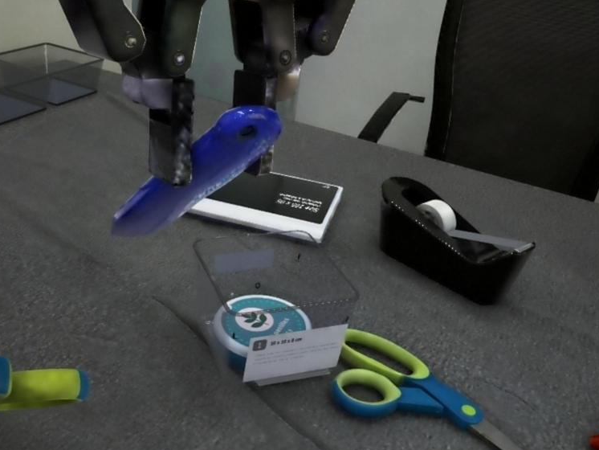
**How far away does point column 518, row 370 sit from the point where this was shot? Measure in centimeters.**
54.8 centimetres

**What's the z-distance of the chair at pixel column 523, row 63 from the camera? Measure in centimeters.**
149.5 centimetres

**How far does the blue box cutter at pixel column 214, row 161 lie from the point of view of this shot? Measure in centimeters.**
23.6 centimetres

**the depth at point column 566, row 307? Measure in centimeters.**
65.0 centimetres

**At what distance from the camera does the clear compartment tray at pixel column 36, row 78 appear? Measure in centimeters.**
87.0 centimetres

**How far off is point column 440, row 100 from whoever took this picture? Measure in centimeters.**
153.4 centimetres

**If I'm looking through this camera, how far away is point column 468, row 240? Measure in centimeters.**
64.5 centimetres

